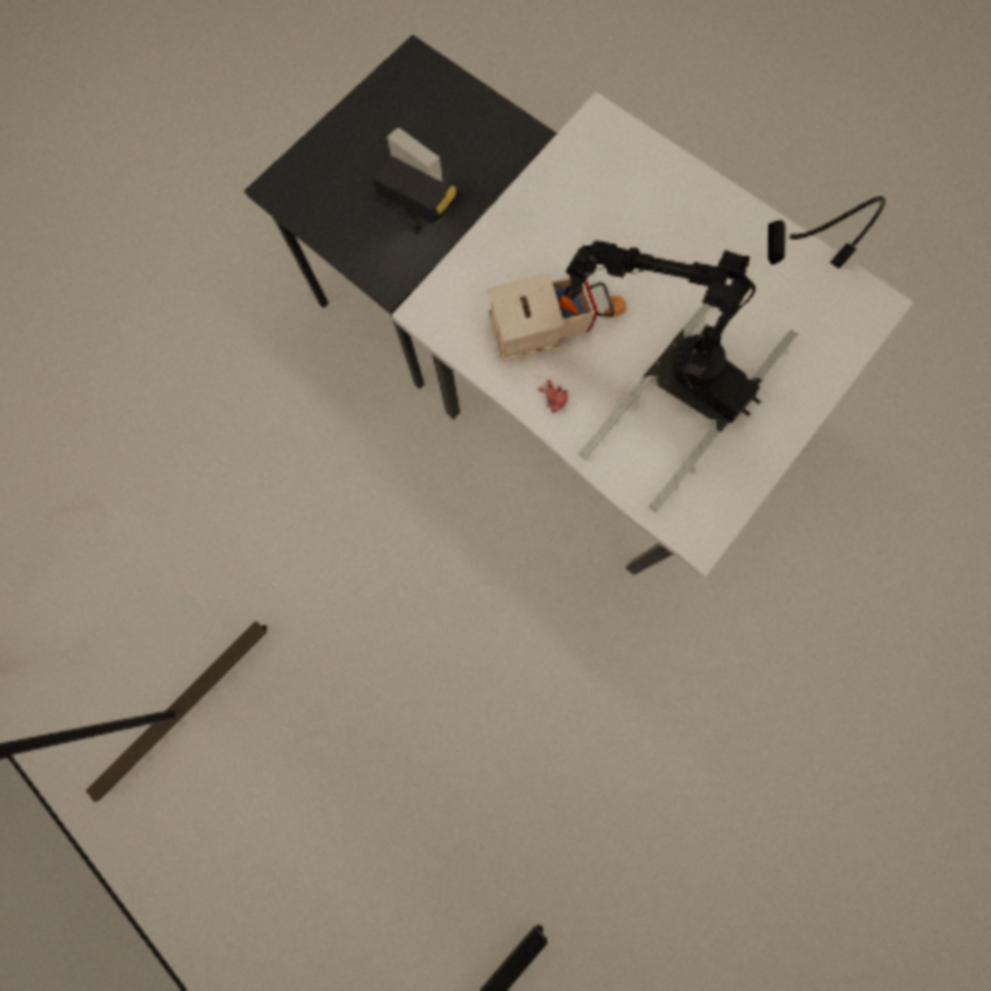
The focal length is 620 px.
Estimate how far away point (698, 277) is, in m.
1.20
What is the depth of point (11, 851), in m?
1.18
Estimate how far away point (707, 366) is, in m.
1.45
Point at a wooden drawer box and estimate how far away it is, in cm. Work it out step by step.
Location: (539, 312)
Edge pixels: (542, 275), (560, 346)
Size in the image = √((560 - 542)² + (346 - 275)²) = 73 px
Real size ≈ 18.1 cm
Distance = focal length × real size / size in the image = 620 × 18.1 / 73 = 153.7 cm
